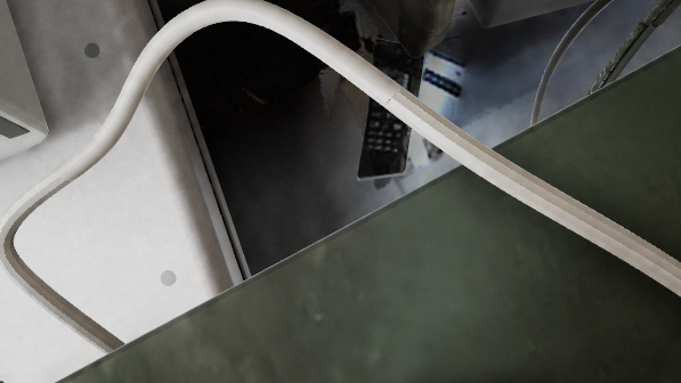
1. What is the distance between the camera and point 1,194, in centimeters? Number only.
77.3
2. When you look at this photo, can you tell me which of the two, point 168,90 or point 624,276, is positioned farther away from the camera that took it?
point 168,90
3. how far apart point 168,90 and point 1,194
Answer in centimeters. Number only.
14.9
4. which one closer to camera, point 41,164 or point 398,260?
point 398,260
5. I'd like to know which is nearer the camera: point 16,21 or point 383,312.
point 383,312
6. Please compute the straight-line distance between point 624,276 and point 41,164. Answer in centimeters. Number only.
62.1
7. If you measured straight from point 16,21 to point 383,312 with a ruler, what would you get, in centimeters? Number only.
63.7
